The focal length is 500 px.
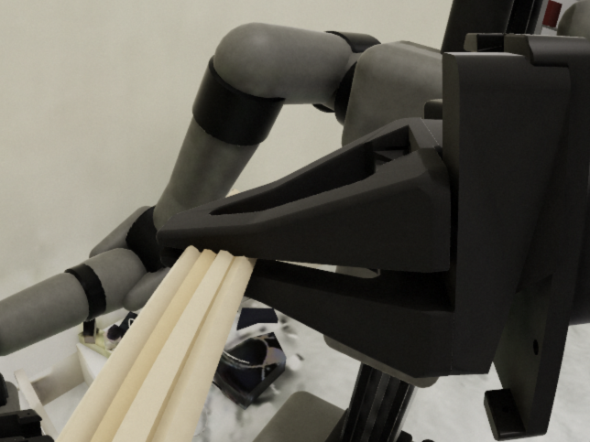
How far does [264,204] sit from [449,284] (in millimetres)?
58

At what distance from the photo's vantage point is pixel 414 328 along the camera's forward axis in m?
0.104

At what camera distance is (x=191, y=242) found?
126 millimetres

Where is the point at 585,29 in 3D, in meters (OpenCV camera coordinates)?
(0.258, -0.175, 0.378)

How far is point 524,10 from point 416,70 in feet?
0.568

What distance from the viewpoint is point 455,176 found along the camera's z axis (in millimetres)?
92

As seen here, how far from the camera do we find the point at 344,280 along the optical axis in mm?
116

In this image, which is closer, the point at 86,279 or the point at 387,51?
the point at 387,51

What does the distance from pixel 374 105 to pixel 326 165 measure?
1.146ft

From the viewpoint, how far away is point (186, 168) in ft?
1.760

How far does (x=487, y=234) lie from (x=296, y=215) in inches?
1.59

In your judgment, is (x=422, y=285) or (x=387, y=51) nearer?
(x=422, y=285)

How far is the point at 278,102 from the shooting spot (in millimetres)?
479

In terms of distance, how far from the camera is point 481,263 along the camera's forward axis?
0.097 metres

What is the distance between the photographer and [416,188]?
0.303 ft

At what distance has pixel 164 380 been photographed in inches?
2.95

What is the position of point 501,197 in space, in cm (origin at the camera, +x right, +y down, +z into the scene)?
(4.0, -0.5, 9.2)

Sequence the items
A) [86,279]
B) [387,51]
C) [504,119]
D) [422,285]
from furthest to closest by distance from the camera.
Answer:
[86,279]
[387,51]
[422,285]
[504,119]

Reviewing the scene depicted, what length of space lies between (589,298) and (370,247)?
0.054m

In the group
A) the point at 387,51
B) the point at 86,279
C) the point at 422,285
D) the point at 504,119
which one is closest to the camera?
the point at 504,119

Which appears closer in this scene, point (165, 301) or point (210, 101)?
point (165, 301)

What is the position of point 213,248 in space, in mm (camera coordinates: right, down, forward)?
(-20, 7, 123)
